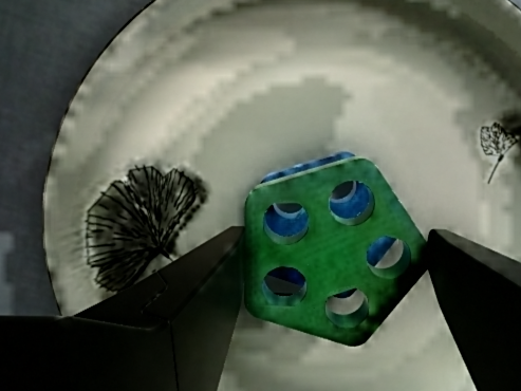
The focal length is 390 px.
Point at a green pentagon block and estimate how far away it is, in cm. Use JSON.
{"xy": [330, 237], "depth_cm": 10.5}
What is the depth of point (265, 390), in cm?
15.0
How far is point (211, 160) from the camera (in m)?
0.14
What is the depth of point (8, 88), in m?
0.14
